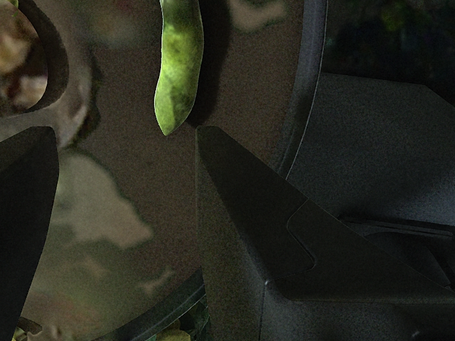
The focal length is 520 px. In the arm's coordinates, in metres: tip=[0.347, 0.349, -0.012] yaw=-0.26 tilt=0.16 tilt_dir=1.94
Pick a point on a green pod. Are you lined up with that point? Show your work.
Green pod: pixel (190, 31)
Where the gripper would land: (158, 90)
Gap right in the picture ≈ 0.009 m
Gap up in the picture ≈ 0.017 m
Picture right, in the arm's axes = (cos(yaw), sin(yaw)) = (cos(-0.26), sin(-0.26)) = (0.966, -0.257)
Picture up, in the arm's axes = (-sin(yaw), cos(yaw)) = (0.257, 0.966)
Move = gap right × picture right + gap up × picture up = 0.009 × (0.966, -0.257) + 0.017 × (0.257, 0.966) = (0.013, 0.014) m
Goal = tip + move = (0.347, 0.349) + (0.013, 0.014) = (0.360, 0.363) m
Distance to move = √(0.013² + 0.014²) = 0.019 m
Lined up (within 0.02 m)? 0.019 < 0.02, so yes
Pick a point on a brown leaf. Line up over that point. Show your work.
Brown leaf: pixel (9, 43)
Where the gripper would land: (158, 90)
Gap right in the picture ≈ -0.040 m
Gap up in the picture ≈ 0.012 m
Picture right, in the arm's axes = (cos(yaw), sin(yaw)) = (cos(-0.26), sin(-0.26)) = (0.966, -0.257)
Picture up, in the arm's axes = (-sin(yaw), cos(yaw)) = (0.257, 0.966)
Move = gap right × picture right + gap up × picture up = -0.040 × (0.966, -0.257) + 0.012 × (0.257, 0.966) = (-0.036, 0.022) m
Goal = tip + move = (0.347, 0.349) + (-0.036, 0.022) = (0.311, 0.371) m
Distance to move = √((-0.036)² + 0.022²) = 0.042 m
Already lined up (within 0.02 m)? 0.042 ≥ 0.02, so no
